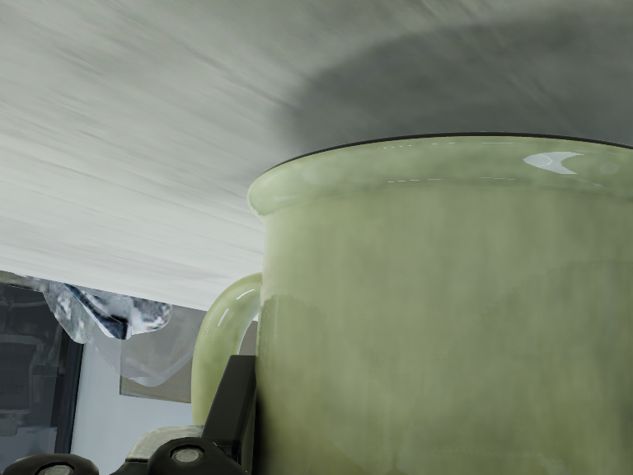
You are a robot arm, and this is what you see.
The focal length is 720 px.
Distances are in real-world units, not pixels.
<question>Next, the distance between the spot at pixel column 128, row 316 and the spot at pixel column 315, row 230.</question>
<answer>155.8cm</answer>
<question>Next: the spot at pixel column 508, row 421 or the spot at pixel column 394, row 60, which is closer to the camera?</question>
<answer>the spot at pixel column 508, row 421</answer>
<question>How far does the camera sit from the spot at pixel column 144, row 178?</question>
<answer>20.6cm</answer>
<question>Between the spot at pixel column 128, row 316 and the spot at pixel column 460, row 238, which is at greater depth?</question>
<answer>the spot at pixel column 128, row 316</answer>
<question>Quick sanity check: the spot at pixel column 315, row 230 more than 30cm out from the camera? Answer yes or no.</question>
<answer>no</answer>
